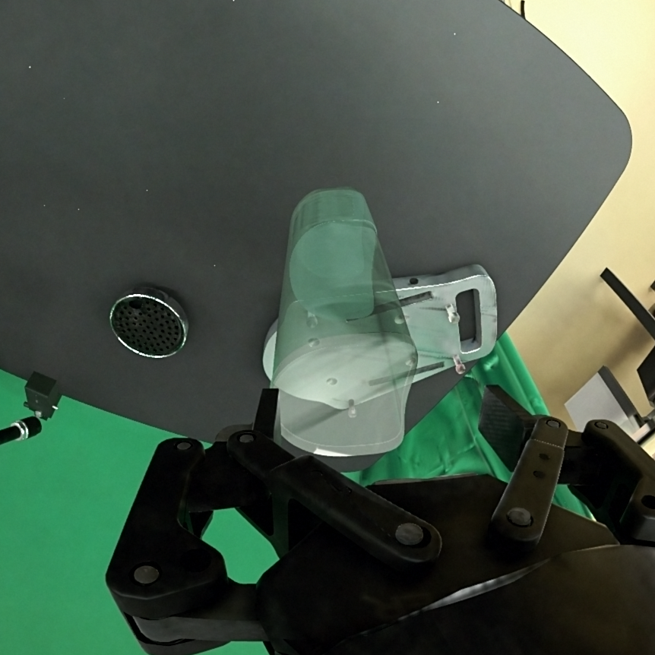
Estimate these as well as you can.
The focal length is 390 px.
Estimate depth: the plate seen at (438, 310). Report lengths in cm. Estimated at 40.9 cm.
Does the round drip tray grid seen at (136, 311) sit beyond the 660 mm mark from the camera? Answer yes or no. no
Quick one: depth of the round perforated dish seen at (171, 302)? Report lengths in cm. Somewhere near 37.6 cm.
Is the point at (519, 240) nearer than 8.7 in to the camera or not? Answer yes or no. no
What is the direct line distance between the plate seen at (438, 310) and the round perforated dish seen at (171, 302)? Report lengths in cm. I'd say 28.4 cm.
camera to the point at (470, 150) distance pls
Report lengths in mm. About 316 mm from the camera.
